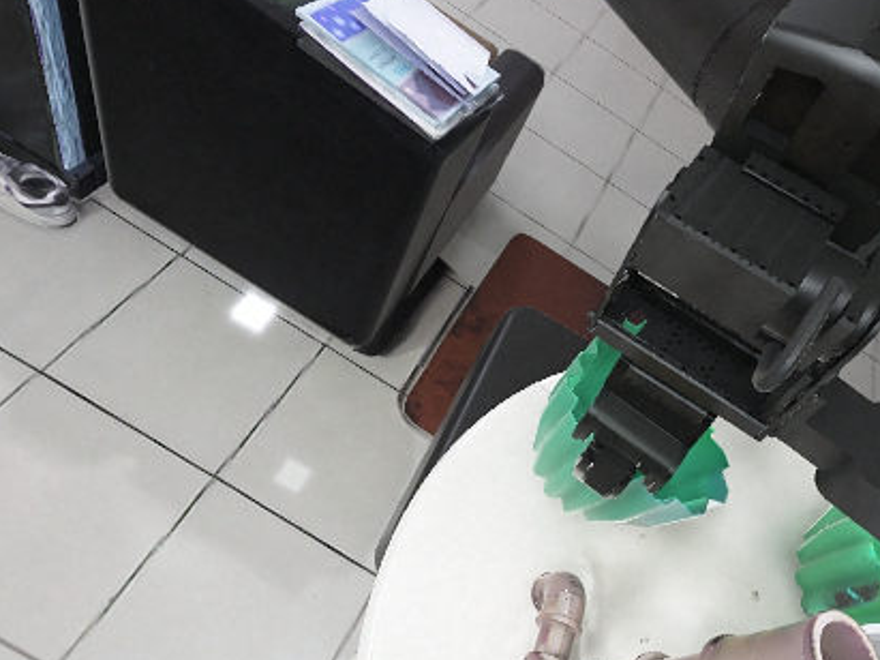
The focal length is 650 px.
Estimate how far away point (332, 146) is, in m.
1.119
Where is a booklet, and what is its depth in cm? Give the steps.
Position in the image: (332, 65)
Edges: (298, 38), (435, 141)
Size in pixels = sqrt((435 - 298)^2 + (141 - 38)^2) = 171 px
Real size: about 26.4 cm
Distance from the camera = focal length * real size / size in pixels = 650 * 26.4 / 171 = 100.4 cm
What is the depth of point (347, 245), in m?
1.290
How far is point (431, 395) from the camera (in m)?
1.612
